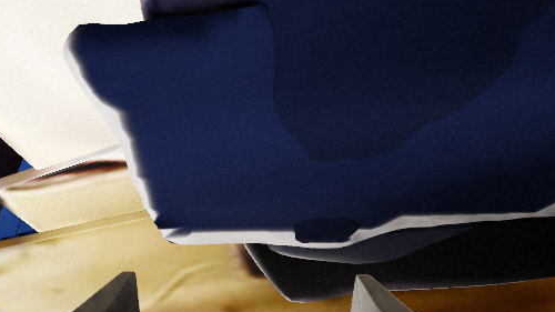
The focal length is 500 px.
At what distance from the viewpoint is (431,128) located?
283mm

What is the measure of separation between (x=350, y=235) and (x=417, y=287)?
12.2 centimetres

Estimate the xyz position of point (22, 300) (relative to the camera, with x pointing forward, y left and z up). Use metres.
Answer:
(0.605, 0.312, -0.177)

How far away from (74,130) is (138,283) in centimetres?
26.4

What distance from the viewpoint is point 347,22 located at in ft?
0.733

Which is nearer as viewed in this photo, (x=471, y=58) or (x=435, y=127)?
(x=471, y=58)

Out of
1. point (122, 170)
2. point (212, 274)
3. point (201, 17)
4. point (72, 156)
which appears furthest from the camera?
point (212, 274)

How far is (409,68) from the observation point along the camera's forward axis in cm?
24.7

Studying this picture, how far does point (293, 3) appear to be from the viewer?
0.713 ft

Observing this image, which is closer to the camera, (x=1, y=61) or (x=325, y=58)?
(x=325, y=58)

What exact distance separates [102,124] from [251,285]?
0.296m

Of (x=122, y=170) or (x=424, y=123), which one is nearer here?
(x=424, y=123)

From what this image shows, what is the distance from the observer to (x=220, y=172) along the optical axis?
304 mm

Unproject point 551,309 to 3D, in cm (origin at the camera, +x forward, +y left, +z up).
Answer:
(64.5, -34.0, -19.1)

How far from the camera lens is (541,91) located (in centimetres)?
26.8

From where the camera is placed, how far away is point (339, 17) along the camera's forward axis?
22.1 cm

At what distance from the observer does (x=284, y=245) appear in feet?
1.236

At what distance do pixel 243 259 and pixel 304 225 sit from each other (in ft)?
0.674

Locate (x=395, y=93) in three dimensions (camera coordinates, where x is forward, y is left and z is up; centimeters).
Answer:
(26.0, -6.1, 3.2)

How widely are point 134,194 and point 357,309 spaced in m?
0.391

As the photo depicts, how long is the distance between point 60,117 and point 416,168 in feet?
0.829

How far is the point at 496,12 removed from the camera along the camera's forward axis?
0.748 ft

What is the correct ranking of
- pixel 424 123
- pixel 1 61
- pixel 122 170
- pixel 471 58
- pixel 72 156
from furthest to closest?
pixel 122 170
pixel 72 156
pixel 1 61
pixel 424 123
pixel 471 58
